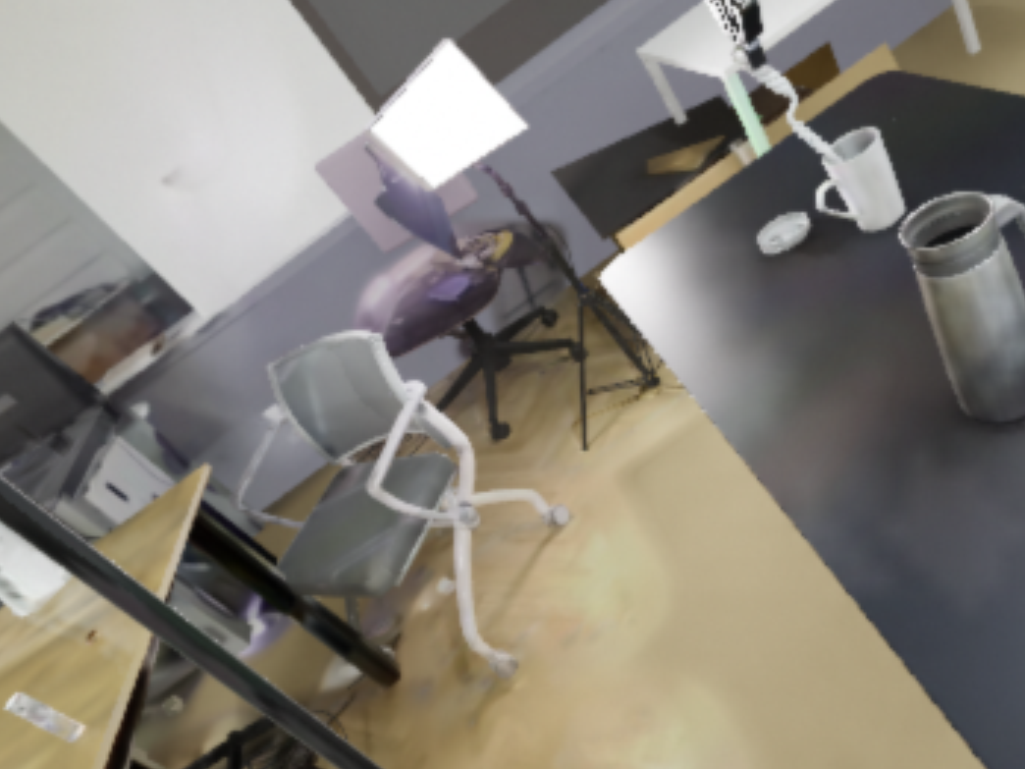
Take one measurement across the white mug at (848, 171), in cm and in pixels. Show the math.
True size ~ 14.0 cm
Opposite edges: (838, 139), (868, 229)
Size in the image = sqrt((868 - 838)**2 + (229 - 139)**2) = 95 px
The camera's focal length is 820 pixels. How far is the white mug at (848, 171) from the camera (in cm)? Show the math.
Distance = focal length * true size / size in the image = 820 * 14.0 / 95 = 120.8 cm
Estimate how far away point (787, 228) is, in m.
1.336
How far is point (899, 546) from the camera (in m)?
0.811
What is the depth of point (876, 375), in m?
1.000
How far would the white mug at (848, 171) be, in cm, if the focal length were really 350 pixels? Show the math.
Distance = focal length * true size / size in the image = 350 * 14.0 / 95 = 51.6 cm
